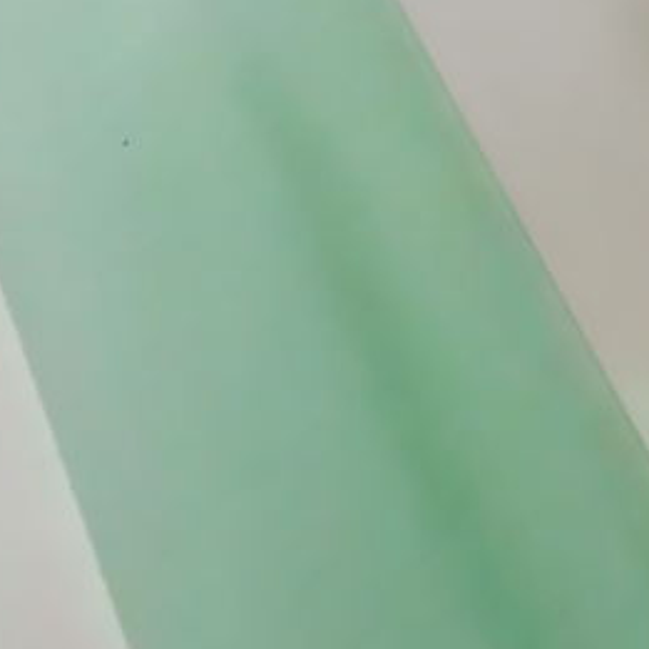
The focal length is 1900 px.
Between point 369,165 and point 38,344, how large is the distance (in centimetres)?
4.1

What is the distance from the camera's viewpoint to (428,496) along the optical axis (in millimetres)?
185

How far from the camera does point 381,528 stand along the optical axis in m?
0.18

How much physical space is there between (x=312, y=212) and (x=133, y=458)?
0.112 ft

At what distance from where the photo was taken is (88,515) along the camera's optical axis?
18.4cm

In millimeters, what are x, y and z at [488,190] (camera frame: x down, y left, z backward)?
(-14, -18, -204)

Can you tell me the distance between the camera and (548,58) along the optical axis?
21.5cm

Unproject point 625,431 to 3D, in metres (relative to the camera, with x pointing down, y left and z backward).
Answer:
(0.011, -0.030, -0.189)

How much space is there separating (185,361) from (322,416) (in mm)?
15

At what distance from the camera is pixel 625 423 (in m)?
0.19

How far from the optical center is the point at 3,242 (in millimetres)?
201

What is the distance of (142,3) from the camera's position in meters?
0.22

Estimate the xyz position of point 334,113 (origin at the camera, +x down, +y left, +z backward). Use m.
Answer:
(-0.023, -0.001, -0.210)

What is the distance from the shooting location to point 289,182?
20.5 centimetres

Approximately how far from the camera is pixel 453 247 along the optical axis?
0.20 meters
